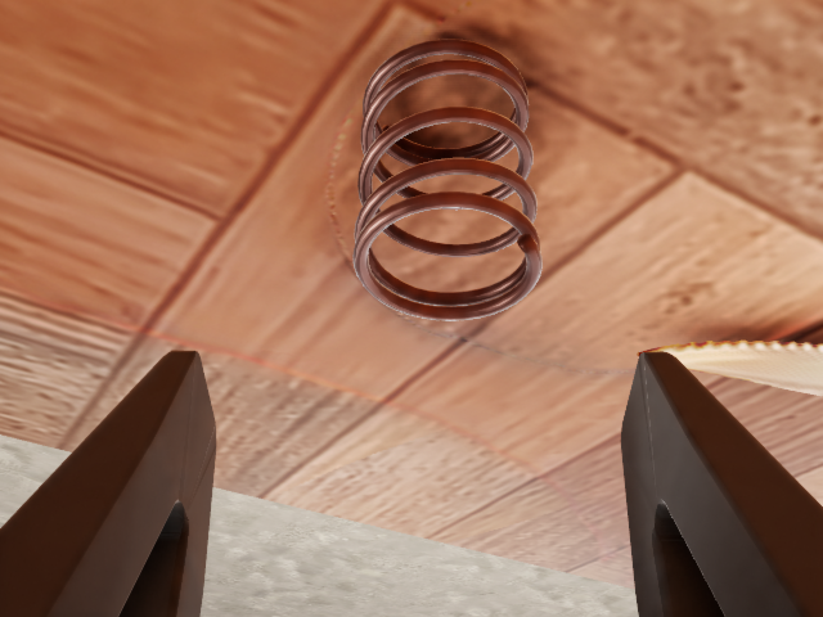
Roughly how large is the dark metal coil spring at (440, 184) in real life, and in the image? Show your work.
Actual size ≈ 3.4 cm
Opposite edges: (429, 41), (452, 321)
Apparent size = √((452 − 429)² + (321 − 41)²) = 281 px
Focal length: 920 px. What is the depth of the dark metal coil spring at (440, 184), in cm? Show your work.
Distance = focal length × actual size ÷ apparent size = 920 × 3.4 ÷ 281 = 11.1 cm
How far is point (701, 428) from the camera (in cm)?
7.8
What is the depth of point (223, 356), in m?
0.178
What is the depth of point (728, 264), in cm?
15.2
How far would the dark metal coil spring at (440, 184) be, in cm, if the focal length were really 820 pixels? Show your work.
Distance = focal length × actual size ÷ apparent size = 820 × 3.4 ÷ 281 = 9.9 cm
